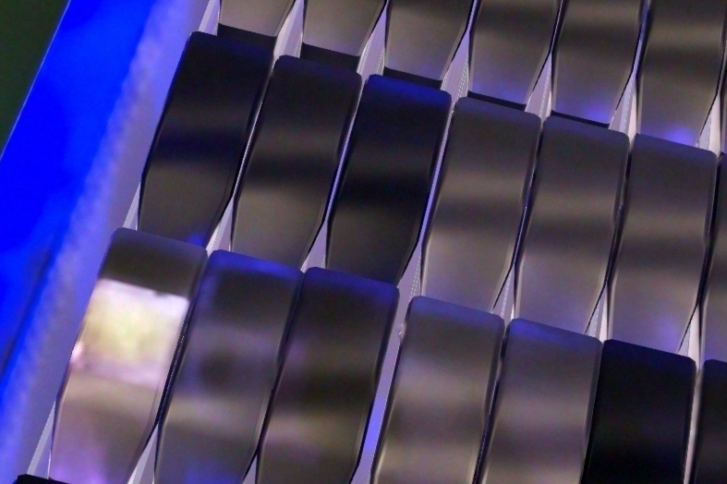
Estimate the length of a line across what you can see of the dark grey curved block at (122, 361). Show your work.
Physical span ≈ 2.0 cm
Endpoints: (72, 346), (170, 376)
Apparent span = √((170 − 72)² + (376 − 346)²) = 102 px
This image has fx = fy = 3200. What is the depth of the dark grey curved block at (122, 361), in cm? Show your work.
Distance = focal length × physical span / apparent span = 3200 × 2.0 / 102 = 62.7 cm
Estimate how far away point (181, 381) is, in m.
0.631
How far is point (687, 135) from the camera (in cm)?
77.6
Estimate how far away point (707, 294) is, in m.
0.703
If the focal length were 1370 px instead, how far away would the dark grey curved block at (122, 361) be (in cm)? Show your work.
Distance = focal length × physical span / apparent span = 1370 × 2.0 / 102 = 26.9 cm
